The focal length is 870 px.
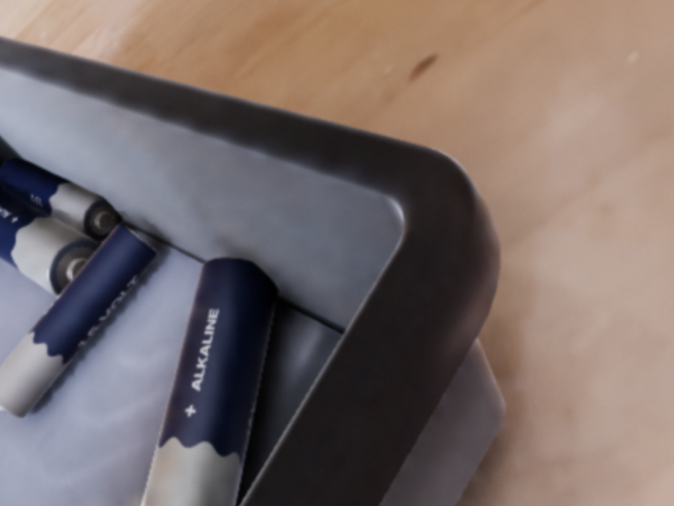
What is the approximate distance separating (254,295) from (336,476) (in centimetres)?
7.1

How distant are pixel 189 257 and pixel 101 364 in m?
0.028

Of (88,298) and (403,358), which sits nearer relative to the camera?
(403,358)

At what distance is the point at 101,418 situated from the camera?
0.531ft

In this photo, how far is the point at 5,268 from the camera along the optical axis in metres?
0.204

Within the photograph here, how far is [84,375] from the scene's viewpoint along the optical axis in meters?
0.170

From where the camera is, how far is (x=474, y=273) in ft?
0.265

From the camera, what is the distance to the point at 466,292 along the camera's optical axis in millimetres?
80

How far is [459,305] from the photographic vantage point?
8.0cm

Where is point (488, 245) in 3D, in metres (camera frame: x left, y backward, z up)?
(-0.014, -0.083, 0.001)

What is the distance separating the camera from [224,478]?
0.427ft

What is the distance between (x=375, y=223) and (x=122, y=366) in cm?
8.8

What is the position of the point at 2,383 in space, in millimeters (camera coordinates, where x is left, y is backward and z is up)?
(66, -166, -26)

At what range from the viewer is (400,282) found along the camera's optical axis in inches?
3.09

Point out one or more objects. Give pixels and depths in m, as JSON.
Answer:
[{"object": "battery", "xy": [125, 264], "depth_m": 0.169}]

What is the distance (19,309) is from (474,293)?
0.140 meters

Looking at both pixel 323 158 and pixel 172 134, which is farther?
pixel 172 134

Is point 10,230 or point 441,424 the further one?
point 10,230
